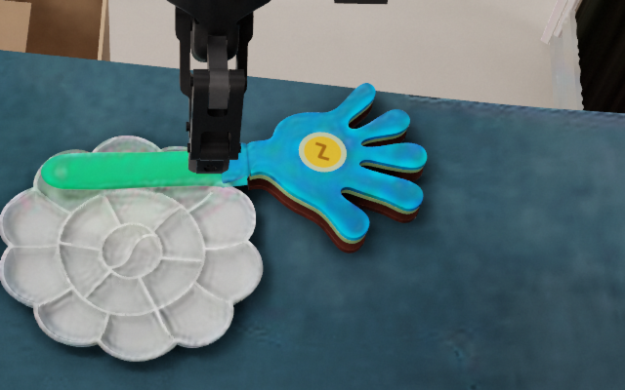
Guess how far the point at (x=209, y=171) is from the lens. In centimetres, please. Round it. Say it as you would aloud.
Sixty-nine centimetres.
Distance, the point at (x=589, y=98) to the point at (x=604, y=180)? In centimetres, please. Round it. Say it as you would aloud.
Seventy-seven centimetres.
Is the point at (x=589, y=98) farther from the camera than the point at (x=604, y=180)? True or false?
True.
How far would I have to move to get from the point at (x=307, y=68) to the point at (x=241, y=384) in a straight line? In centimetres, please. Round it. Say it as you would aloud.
One hundred three centimetres.
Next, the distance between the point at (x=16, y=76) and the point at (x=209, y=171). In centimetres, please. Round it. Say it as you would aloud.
Thirty centimetres.
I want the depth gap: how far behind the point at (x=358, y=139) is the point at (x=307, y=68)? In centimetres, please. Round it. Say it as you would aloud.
Ninety centimetres.
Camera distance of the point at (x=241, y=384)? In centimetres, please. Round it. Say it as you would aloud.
Eighty-three centimetres.
